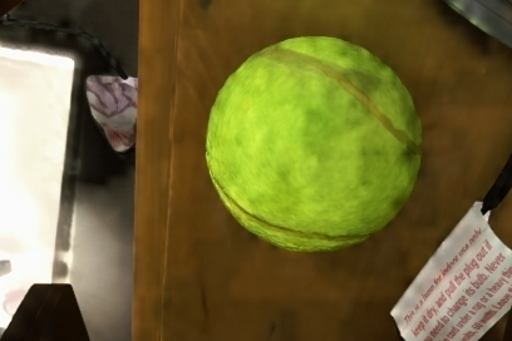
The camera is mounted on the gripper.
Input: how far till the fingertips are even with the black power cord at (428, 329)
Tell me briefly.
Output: Roughly 59 millimetres ahead of the tips.
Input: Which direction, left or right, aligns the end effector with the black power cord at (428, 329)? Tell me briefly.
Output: Confirmed: right.
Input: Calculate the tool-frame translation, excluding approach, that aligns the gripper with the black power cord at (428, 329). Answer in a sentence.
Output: Move 50 millimetres right and 93 millimetres down.
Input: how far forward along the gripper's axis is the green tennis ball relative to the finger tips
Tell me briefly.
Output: Around 22 millimetres to go.
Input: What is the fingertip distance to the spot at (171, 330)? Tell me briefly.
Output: Close to 162 millimetres.
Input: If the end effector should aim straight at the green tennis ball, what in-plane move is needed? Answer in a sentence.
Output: Adjust 2 millimetres left and 10 millimetres up.
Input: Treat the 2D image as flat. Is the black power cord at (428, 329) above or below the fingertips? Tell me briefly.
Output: In the 2D image, the black power cord at (428, 329) is below the fingertips.
